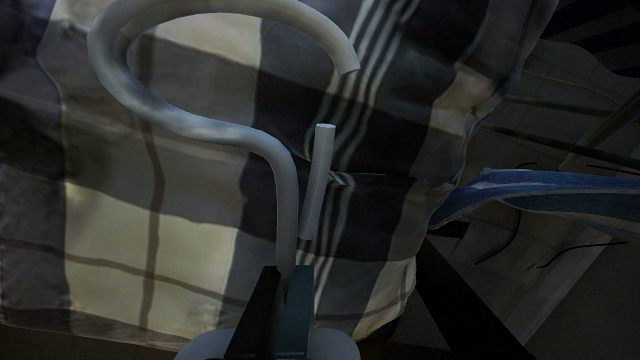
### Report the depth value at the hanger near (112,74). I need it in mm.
48 millimetres, roughly.

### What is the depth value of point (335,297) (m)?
It's 0.253 metres away.

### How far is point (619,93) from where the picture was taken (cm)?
About 90.9 centimetres from the camera.

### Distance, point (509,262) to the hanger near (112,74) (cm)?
That's roughly 150.7 centimetres.

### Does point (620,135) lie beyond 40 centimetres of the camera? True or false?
True.

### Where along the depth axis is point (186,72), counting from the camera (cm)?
I'd estimate 16.9 centimetres.

